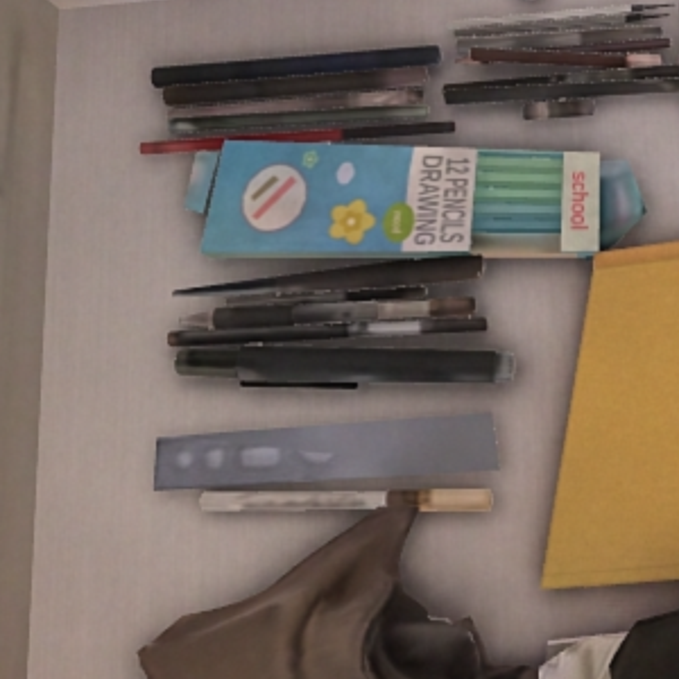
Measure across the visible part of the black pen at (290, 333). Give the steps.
True size ≈ 15.0 cm
Edges: (167, 339), (488, 324)
Size in the image = sqrt((488 - 167)^2 + (339 - 324)^2) = 321 px
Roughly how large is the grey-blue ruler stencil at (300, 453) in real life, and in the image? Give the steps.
True size ≈ 15.7 cm
Edges: (156, 463), (495, 441)
Size in the image = sqrt((495 - 156)^2 + (463 - 441)^2) = 340 px
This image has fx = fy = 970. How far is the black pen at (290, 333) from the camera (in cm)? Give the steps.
Distance from the camera = focal length * true size / size in the image = 970 * 15.0 / 321 = 45.3 cm
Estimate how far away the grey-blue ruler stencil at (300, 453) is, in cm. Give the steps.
Distance from the camera = focal length * true size / size in the image = 970 * 15.7 / 340 = 44.8 cm
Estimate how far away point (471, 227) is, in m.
0.434
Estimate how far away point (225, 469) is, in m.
0.444
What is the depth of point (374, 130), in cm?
46.0
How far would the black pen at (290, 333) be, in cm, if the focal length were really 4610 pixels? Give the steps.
Distance from the camera = focal length * true size / size in the image = 4610 * 15.0 / 321 = 215.4 cm
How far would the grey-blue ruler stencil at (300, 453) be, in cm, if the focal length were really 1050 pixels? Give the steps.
Distance from the camera = focal length * true size / size in the image = 1050 * 15.7 / 340 = 48.5 cm
